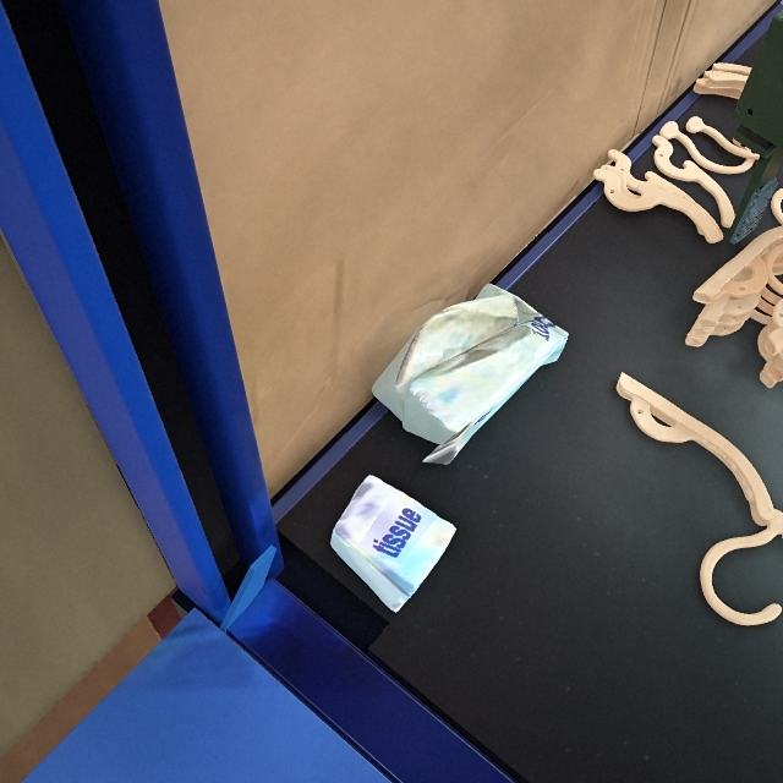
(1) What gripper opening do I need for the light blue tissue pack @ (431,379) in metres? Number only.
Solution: 0.070
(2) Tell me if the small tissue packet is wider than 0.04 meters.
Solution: yes
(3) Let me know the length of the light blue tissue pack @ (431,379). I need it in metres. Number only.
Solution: 0.115
